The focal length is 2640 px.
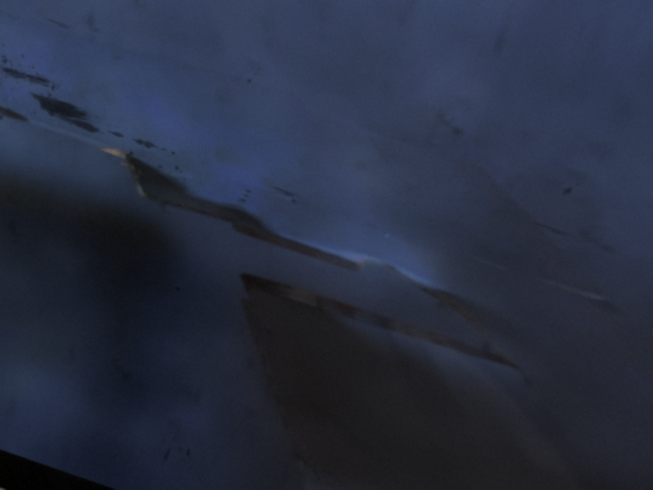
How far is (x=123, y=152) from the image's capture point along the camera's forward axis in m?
4.306
